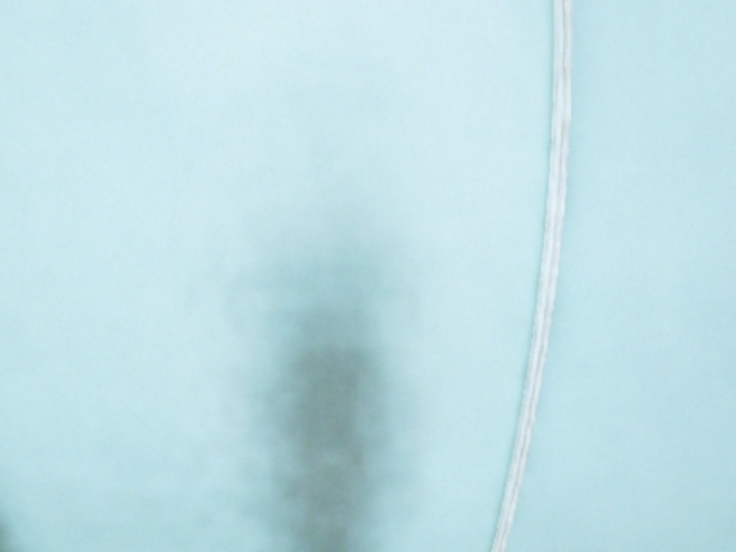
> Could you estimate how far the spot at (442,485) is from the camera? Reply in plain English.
The camera is 42.1 centimeters from the spot at (442,485).
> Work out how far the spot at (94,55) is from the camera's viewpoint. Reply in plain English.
31.4 centimeters from the camera.
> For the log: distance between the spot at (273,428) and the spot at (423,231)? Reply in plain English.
That's roughly 17.8 centimeters.
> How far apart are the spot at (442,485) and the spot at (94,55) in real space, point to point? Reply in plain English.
Approximately 40.5 centimeters.
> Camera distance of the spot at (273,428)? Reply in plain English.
Maybe 39.4 centimeters.
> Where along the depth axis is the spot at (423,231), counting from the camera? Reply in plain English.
Depth: 36.6 centimeters.
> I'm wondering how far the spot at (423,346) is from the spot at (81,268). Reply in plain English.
Somewhere around 24.5 centimeters.
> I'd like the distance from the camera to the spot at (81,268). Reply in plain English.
I'd estimate 35.0 centimeters.
